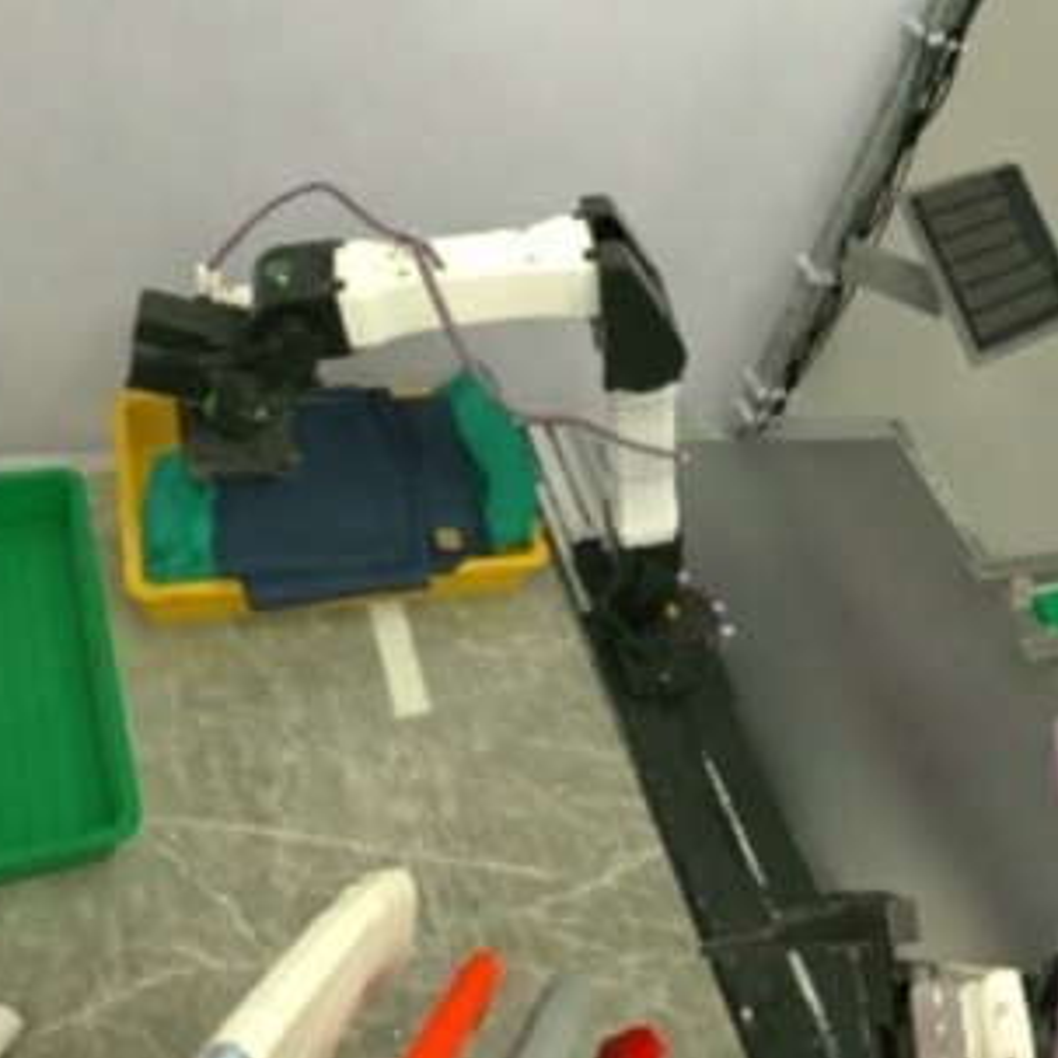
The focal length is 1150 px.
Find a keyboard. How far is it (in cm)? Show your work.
Pixel: (975, 232)
Opposite edges: (968, 178), (1036, 328)
Size in the image = √((1036 - 968)² + (328 - 178)²) = 165 px
Physical size ≈ 17.9 cm
Depth = focal length · physical size / size in the image = 1150 · 17.9 / 165 = 124.8 cm
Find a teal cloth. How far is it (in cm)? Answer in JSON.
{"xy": [518, 483], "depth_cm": 115.6}
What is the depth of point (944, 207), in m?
1.21
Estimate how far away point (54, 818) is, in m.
0.87
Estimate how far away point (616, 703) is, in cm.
109.7
